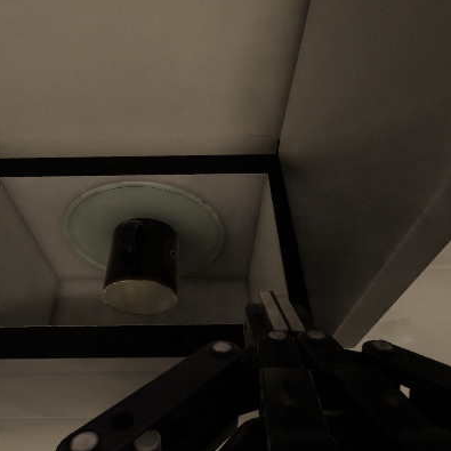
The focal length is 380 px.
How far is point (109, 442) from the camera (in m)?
0.08
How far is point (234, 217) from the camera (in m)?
0.48
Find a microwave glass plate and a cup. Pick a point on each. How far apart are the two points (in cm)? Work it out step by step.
Microwave glass plate: pixel (91, 239), depth: about 51.2 cm
Cup: pixel (146, 292), depth: about 50.2 cm
Offset across the image: about 10.3 cm
Depth offset = 51.2 - 50.2 = 1.0 cm
Straight-line distance = sqrt(offset across the image^2 + depth offset^2) = sqrt(10.3^2 + 1.0^2) = 10.3 cm
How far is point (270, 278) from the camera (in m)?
0.41
